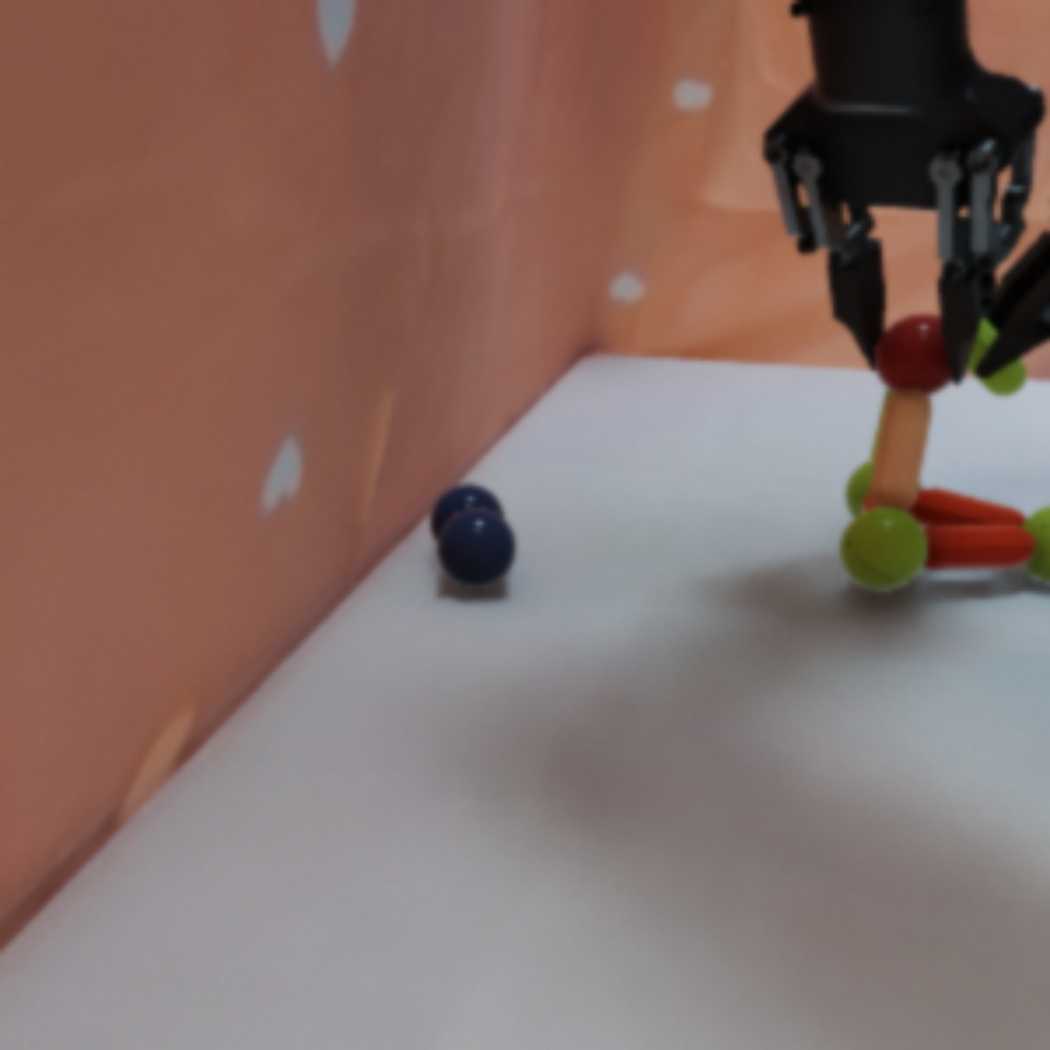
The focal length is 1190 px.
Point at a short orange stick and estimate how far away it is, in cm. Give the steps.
Position in the image: (887, 484)
Endpoints: (890, 507), (912, 388)
Span in the image = √((912 − 890)² + (507 − 388)²) = 121 px
Actual span ≈ 5.1 cm
Distance = focal length × actual span / span in the image = 1190 × 5.1 / 121 = 50.2 cm
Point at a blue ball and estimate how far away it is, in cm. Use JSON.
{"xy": [474, 558], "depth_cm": 50.1}
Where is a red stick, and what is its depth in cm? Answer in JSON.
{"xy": [981, 540], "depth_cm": 49.9}
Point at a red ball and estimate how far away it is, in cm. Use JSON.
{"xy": [915, 365], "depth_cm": 49.0}
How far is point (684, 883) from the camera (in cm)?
32.9
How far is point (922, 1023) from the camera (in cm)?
27.9
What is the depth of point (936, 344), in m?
0.486
